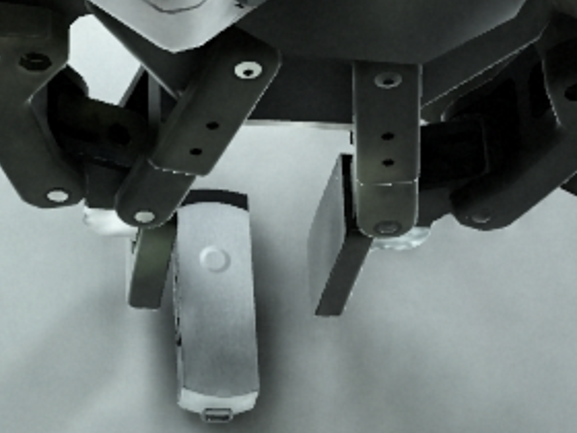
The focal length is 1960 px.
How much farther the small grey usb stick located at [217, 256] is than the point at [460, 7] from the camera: 5.4 inches.
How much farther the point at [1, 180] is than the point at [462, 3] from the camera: 5.9 inches.
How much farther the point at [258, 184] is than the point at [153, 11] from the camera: 9.4 inches.
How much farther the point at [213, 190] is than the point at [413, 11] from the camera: 5.9 inches.
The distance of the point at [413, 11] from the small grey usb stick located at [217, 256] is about 5.9 inches.
